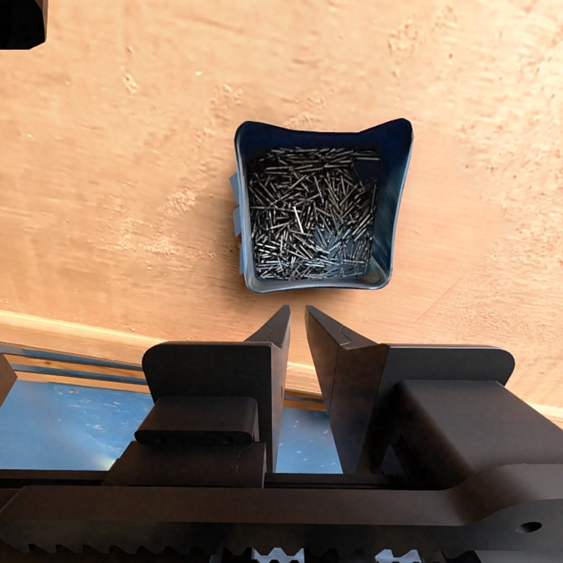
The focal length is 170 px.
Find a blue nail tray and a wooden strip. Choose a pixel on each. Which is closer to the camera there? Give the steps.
Blue nail tray: at (393, 141), depth ≈ 11.0 cm
Wooden strip: at (128, 385), depth ≈ 59.4 cm
Depths: 11.0 < 59.4
Answer: blue nail tray
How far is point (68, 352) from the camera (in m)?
0.18
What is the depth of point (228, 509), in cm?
2.3
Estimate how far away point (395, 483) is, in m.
0.03
